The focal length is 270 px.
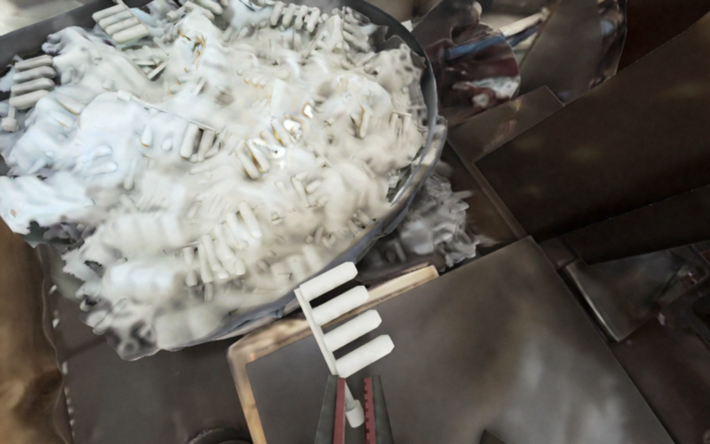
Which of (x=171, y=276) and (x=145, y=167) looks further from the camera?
(x=145, y=167)

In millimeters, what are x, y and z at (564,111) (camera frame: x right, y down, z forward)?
(156, -82, 200)

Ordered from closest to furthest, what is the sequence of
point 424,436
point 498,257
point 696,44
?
point 696,44 → point 424,436 → point 498,257

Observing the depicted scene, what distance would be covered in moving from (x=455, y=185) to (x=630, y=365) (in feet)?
0.78

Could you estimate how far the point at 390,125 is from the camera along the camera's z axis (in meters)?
0.25

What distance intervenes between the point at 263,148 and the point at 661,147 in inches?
10.41

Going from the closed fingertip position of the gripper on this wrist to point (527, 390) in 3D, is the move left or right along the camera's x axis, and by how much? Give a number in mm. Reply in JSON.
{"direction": "right", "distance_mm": 146}

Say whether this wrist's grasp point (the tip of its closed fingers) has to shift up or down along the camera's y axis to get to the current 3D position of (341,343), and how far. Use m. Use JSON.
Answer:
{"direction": "up", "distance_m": 0.023}

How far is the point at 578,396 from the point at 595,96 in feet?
0.78

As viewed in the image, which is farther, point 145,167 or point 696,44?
point 145,167

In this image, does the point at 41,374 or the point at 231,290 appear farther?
the point at 41,374

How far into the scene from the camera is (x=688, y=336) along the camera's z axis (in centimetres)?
25.9

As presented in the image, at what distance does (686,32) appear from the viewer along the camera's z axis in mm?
134

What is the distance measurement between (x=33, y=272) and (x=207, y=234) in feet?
1.14

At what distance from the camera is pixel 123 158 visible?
21.0 centimetres

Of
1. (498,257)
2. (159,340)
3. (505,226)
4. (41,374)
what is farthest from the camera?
(41,374)

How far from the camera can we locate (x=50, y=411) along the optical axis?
0.935 ft

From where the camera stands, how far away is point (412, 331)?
236 mm

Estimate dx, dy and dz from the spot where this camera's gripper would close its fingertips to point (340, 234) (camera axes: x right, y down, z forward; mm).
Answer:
(-12, -70, 100)

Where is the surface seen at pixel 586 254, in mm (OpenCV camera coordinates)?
(225, 31, 260)

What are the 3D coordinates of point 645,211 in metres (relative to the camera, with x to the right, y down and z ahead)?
(0.220, -0.008, 0.203)

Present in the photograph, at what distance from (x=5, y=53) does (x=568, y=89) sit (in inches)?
25.85

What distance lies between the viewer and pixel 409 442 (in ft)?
0.68

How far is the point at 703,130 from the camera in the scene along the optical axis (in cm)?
14.3

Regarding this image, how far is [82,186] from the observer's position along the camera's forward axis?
20.0 centimetres

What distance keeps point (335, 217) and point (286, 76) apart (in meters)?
0.14

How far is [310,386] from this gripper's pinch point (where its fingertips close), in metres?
0.11
